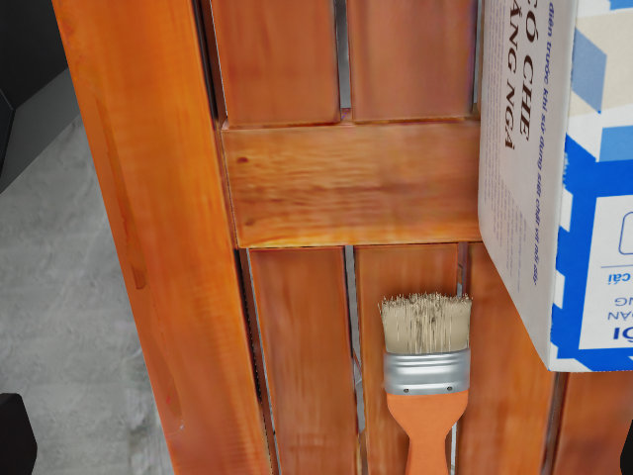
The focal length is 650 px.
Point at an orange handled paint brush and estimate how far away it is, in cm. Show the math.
Position in the image: (427, 415)
Endpoints: (383, 382), (469, 382)
Size in pixels = 469 - 383 = 86 px
Physical size ≈ 3.6 cm
Depth = focal length * physical size / size in pixels = 650 * 3.6 / 86 = 27.2 cm
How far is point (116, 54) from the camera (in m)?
0.217
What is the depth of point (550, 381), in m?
0.284
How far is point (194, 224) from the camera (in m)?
0.249
